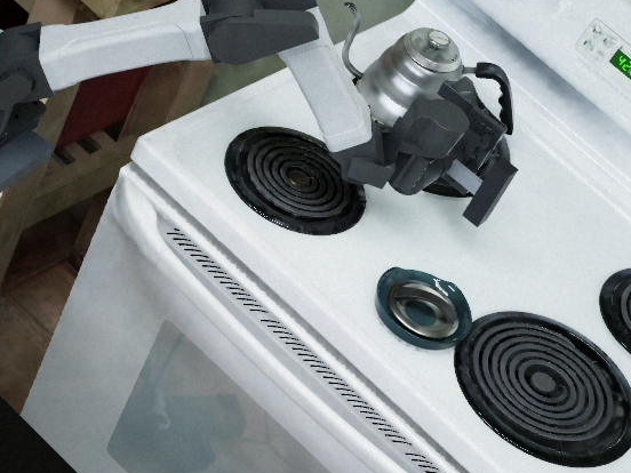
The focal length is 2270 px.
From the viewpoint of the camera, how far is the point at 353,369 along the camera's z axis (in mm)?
2758

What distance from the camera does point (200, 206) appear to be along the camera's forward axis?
2.806 meters

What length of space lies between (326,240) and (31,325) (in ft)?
3.588

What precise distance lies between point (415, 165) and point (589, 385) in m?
0.350

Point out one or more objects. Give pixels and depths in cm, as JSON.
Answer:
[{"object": "dark teal round dish", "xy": [440, 285], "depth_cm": 283.4}]

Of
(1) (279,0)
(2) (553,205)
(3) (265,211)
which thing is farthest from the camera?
(2) (553,205)

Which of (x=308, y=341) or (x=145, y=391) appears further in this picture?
(x=145, y=391)

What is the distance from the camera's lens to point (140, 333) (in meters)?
2.963

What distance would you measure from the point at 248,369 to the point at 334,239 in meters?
0.197

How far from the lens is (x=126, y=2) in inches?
120.35

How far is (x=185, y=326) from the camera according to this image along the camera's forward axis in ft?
9.519

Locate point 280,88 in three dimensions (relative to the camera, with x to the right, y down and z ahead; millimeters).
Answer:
(-46, -197, 3017)

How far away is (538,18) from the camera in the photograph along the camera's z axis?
10.063 ft

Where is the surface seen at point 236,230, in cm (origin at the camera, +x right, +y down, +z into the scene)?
(-9.7, -0.8, 278.2)

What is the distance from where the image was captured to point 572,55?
10.008 ft

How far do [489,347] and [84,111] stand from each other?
1.007 meters

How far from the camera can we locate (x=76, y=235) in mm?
3992

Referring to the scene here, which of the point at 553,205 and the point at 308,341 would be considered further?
the point at 553,205
